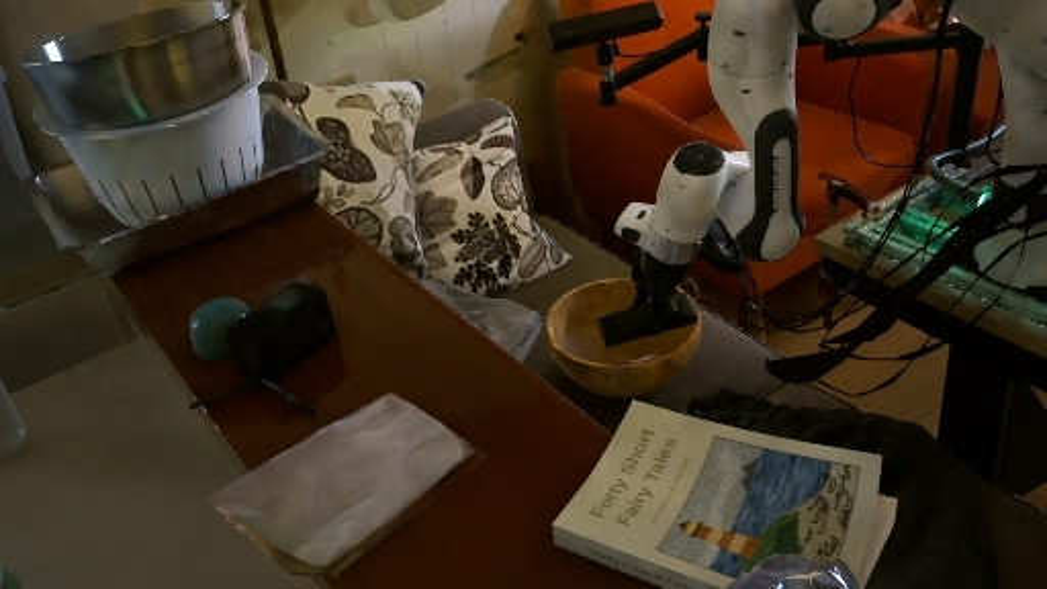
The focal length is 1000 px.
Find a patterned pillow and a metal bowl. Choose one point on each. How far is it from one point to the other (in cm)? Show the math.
Patterned pillow: at (465, 215), depth ~ 208.0 cm
Metal bowl: at (195, 70), depth ~ 103.7 cm
Offset across the image ~ 23.0 cm
Depth offset = 208.0 - 103.7 = 104.3 cm
Straight-line distance = sqrt(offset across the image**2 + depth offset**2) = sqrt(23.0**2 + 104.3**2) = 106.8 cm
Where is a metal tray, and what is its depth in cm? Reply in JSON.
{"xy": [301, 152], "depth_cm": 122.6}
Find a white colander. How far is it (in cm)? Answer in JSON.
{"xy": [164, 174], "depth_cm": 107.4}
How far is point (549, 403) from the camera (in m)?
0.841
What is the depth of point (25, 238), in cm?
156.3
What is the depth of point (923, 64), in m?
2.410
